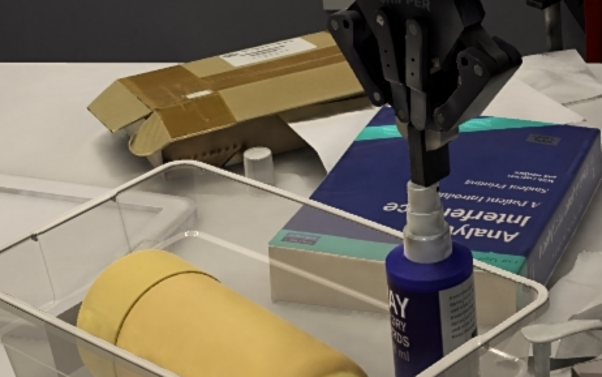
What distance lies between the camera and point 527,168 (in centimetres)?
137.7

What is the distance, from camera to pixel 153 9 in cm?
281.1

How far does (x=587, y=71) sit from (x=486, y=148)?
248 millimetres

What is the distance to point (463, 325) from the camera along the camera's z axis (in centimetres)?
106.1

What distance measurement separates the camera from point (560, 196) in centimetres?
133.4

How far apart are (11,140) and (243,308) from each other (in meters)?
0.54

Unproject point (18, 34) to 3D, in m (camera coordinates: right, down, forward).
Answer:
(-0.437, -0.239, 2.882)

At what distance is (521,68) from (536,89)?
0.132 feet

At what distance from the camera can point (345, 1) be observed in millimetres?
2728

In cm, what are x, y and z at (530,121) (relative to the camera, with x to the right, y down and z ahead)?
(18.2, -5.3, 144.9)

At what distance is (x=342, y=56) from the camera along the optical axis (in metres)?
1.55

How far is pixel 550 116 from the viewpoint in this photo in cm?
146.5

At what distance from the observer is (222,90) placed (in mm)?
1508

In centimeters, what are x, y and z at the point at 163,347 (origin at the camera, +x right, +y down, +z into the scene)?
(-8.3, 9.6, 112.6)

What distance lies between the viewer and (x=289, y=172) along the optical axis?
150.4 centimetres
